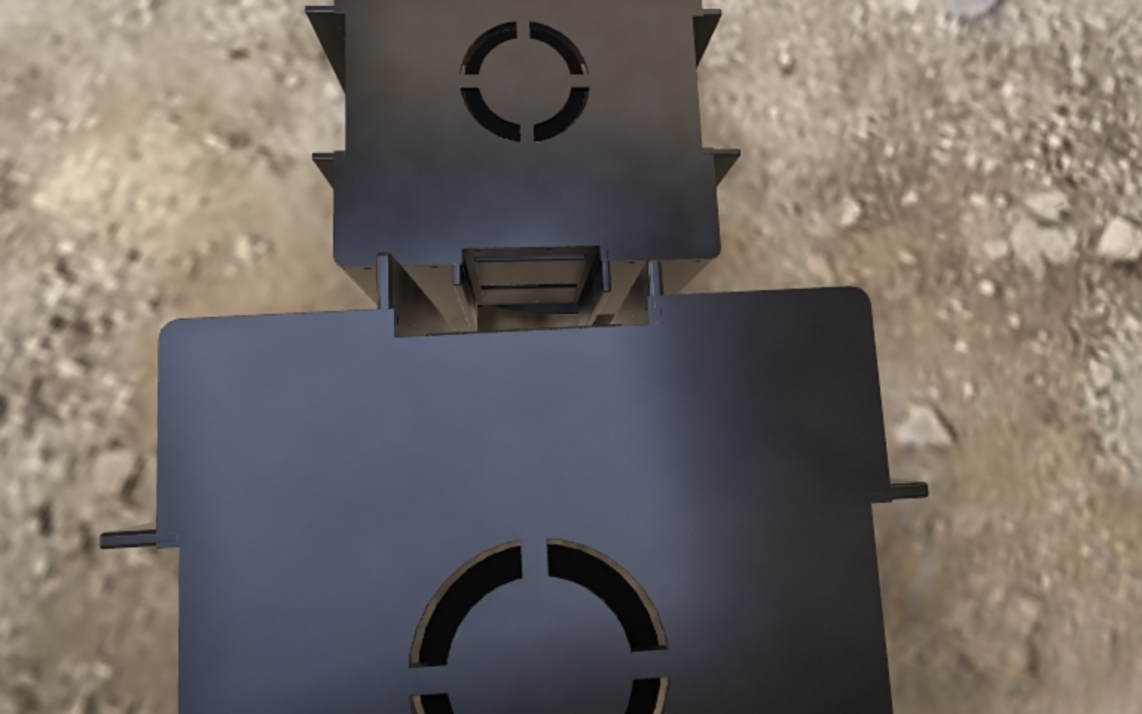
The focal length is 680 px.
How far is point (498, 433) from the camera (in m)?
0.060
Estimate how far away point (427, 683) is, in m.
0.057
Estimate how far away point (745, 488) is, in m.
0.060
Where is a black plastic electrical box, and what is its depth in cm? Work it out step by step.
Location: (397, 430)
Edge pixels: (156, 482), (926, 482)
Apparent span = 926 − 156 = 770 px
True span ≈ 6.8 cm
Distance = focal length × true span / apparent span = 680 × 6.8 / 770 = 6.0 cm
